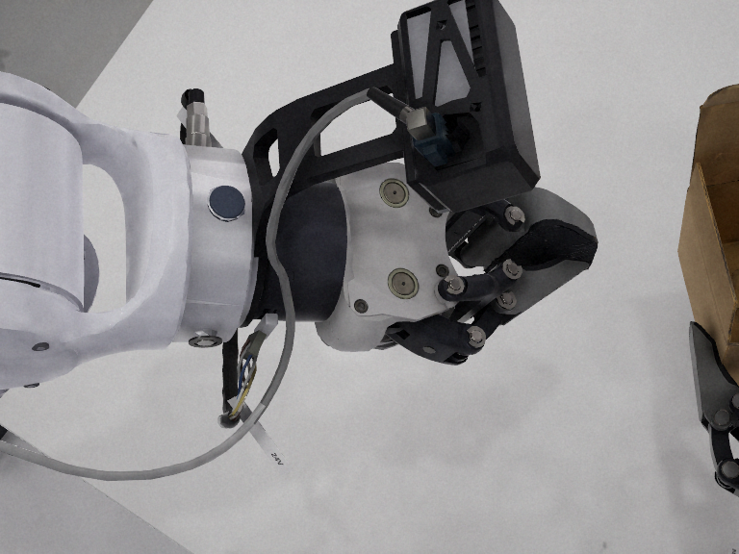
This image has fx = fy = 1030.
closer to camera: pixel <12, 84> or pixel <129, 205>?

pixel <12, 84>

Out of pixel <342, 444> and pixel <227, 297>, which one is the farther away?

pixel <342, 444>

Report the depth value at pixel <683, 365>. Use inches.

25.2 inches

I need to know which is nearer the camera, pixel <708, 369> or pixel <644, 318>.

pixel <708, 369>

